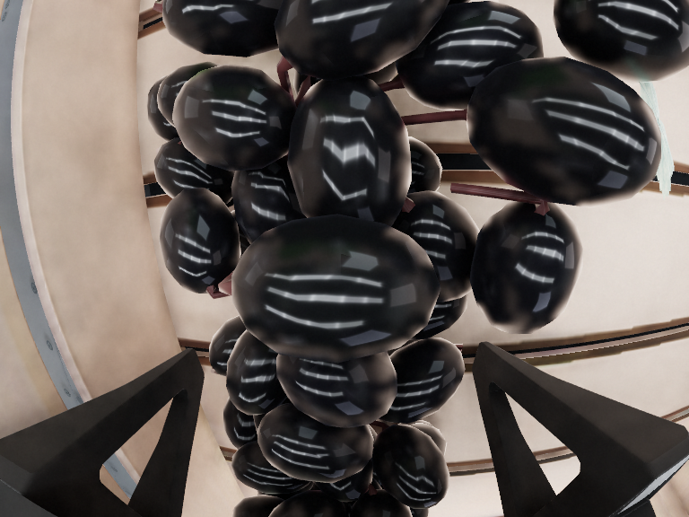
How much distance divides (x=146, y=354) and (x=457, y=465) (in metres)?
0.154

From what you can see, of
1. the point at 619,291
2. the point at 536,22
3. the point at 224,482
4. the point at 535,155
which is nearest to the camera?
the point at 535,155

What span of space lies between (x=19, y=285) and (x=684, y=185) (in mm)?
410

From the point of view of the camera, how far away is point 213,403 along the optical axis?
0.141 metres

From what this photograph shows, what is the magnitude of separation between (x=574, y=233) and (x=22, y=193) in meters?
0.124

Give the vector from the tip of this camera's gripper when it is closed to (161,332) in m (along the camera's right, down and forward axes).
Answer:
(-0.075, -0.004, 0.015)

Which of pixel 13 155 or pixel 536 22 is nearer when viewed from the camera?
pixel 13 155

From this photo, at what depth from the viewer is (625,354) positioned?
10.5 centimetres

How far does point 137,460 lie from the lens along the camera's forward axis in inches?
3.57

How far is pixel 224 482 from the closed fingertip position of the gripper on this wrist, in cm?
12.6

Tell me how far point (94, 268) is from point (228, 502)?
15.8 centimetres

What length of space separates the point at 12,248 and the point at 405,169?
0.280 m

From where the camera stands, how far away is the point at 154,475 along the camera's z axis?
0.073 meters

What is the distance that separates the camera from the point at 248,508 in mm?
79

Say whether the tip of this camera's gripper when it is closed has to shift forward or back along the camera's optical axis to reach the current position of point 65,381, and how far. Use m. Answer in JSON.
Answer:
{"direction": "forward", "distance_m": 0.075}

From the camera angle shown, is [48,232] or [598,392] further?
[598,392]

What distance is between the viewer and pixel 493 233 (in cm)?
4.1

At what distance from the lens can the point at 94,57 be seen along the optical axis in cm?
7.4

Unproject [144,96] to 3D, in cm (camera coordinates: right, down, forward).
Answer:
(-7.9, -6.4, 10.0)

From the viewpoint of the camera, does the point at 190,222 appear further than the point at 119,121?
No

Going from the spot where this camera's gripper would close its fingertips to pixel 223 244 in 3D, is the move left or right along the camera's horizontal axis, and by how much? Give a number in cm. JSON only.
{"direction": "left", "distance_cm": 2.1}

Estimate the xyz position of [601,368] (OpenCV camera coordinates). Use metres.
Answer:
(0.117, 0.050, 0.108)

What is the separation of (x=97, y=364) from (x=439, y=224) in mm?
112

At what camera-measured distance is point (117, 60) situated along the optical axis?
8.5 cm

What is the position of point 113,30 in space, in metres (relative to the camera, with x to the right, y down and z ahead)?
(-0.088, -0.086, 0.078)

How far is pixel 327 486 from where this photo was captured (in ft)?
0.224

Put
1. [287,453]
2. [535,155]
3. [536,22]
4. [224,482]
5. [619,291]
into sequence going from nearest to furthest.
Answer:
[535,155]
[287,453]
[536,22]
[619,291]
[224,482]
